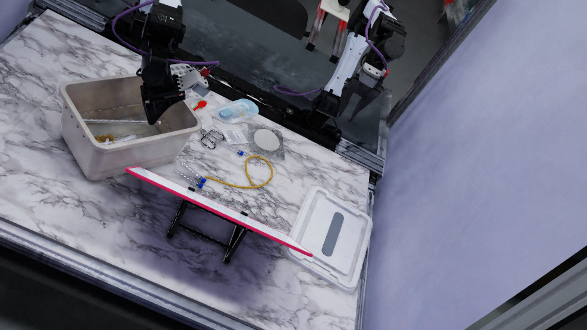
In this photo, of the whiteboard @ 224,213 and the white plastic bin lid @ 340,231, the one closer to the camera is the whiteboard.
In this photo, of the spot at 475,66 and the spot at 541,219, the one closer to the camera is the spot at 541,219.
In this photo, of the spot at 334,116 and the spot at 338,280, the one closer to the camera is the spot at 338,280.
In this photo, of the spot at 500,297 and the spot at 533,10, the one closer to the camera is the spot at 500,297.
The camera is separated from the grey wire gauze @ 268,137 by 1.7 meters.
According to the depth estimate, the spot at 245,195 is 1.5 meters from the camera.
